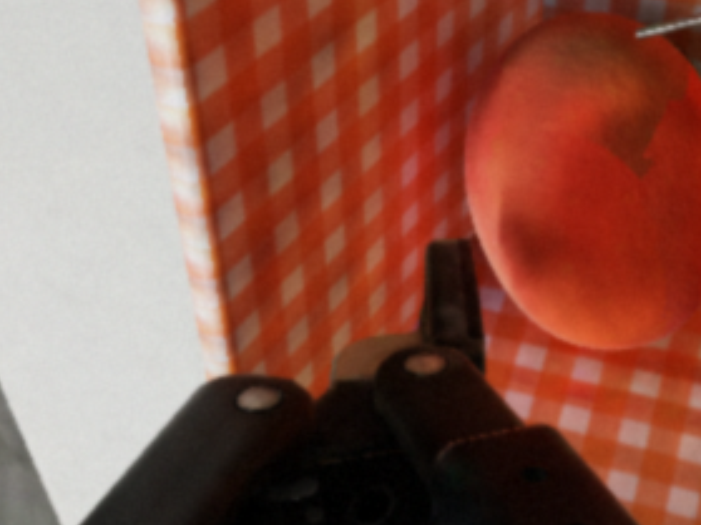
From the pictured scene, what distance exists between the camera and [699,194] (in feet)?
0.57

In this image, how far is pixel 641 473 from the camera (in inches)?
7.46

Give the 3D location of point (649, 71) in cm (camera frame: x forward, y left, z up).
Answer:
(17.3, -4.7, 3.0)

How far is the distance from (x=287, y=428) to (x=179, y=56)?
0.04 meters

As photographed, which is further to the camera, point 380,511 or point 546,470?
point 380,511

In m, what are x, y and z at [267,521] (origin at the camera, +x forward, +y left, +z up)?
(0.120, 0.009, -0.028)

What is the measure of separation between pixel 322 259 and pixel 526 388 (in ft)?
0.17

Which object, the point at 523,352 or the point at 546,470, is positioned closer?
the point at 546,470

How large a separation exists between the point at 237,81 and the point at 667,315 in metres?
0.08

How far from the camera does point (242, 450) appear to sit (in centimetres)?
11.1

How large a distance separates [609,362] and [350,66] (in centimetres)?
7.9

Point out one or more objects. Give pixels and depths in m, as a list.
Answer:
- red toy fruit (599, 229): 0.169 m

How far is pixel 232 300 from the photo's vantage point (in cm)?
15.2

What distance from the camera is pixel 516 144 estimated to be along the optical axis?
17.2 centimetres

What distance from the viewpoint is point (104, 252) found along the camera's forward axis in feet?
1.03

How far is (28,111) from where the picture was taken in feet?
0.95

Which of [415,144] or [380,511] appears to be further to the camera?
[415,144]

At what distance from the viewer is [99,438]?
0.38 metres
